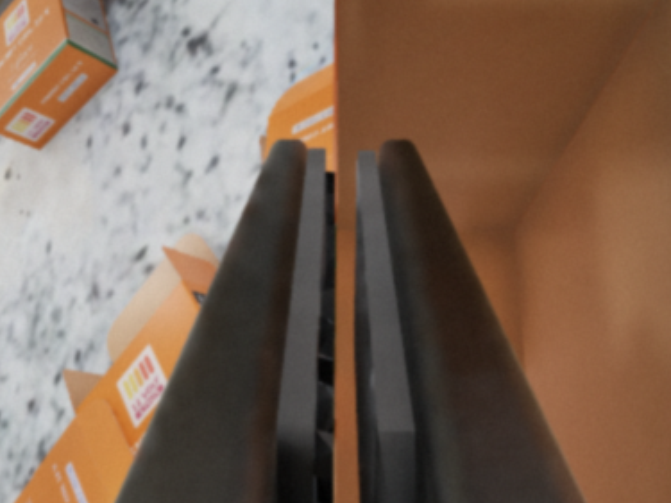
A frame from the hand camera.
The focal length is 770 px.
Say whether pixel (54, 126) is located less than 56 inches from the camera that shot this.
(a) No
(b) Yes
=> b
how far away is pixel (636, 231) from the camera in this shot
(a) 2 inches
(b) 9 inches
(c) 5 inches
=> c
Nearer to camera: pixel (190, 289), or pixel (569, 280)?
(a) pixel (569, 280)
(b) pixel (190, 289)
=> a
